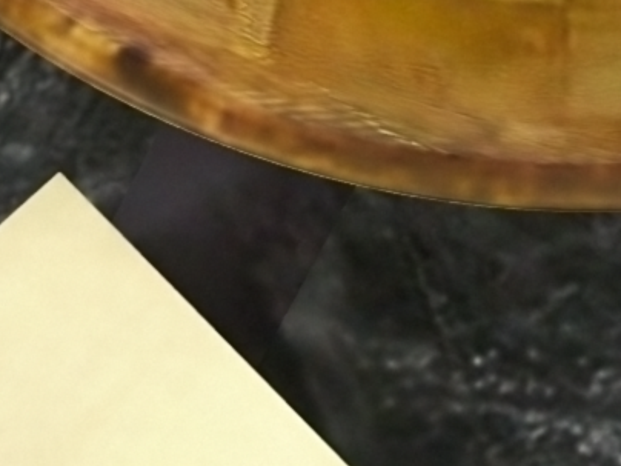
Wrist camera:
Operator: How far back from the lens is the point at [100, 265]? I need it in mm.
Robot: The point at [100, 265] lies at roughly 220 mm from the camera.
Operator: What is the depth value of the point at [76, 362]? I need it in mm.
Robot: The picture puts the point at [76, 362] at a depth of 216 mm.
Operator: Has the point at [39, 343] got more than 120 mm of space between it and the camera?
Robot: Yes
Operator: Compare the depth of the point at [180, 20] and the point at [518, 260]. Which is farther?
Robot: Of the two, the point at [180, 20] and the point at [518, 260], the farther is the point at [518, 260].
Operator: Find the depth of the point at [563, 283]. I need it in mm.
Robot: By my estimate, the point at [563, 283] is 278 mm from the camera.
